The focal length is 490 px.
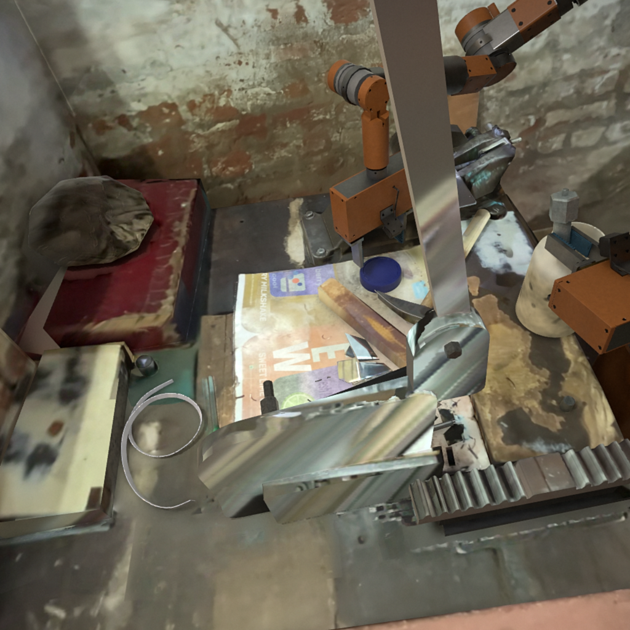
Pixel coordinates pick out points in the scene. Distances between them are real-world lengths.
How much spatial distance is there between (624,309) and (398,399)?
0.854 ft

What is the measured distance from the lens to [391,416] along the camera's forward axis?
0.54 m

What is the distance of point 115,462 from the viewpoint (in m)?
0.77

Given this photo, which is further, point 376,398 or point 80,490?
point 80,490

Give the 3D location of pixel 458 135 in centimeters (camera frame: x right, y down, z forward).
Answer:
(28.6, -36.0, 97.8)

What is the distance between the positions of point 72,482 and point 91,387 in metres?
0.16

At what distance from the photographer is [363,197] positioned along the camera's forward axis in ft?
2.51

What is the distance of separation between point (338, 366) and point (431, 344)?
395mm

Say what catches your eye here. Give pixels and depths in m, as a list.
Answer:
- brown wooden bar [384, 333]: 0.835 m
- shiny metal scrap [362, 352]: 0.850 m
- cream topped box [74, 413]: 0.790 m
- shiny metal structure [318, 460]: 0.594 m
- dark crumpled rag [90, 224]: 0.899 m
- blue jar lid [371, 275]: 0.937 m

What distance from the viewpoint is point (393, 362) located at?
0.83m

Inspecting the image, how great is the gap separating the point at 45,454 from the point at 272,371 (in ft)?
1.21

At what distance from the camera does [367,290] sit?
942 mm

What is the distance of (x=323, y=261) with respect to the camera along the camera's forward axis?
0.99 metres

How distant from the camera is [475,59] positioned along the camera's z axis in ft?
2.61

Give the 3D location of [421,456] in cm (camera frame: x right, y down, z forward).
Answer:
(13.4, 17.8, 61.7)

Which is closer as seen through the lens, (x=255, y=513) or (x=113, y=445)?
(x=255, y=513)

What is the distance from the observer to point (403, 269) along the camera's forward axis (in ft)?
3.15

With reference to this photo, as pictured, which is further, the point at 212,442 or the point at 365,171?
the point at 365,171
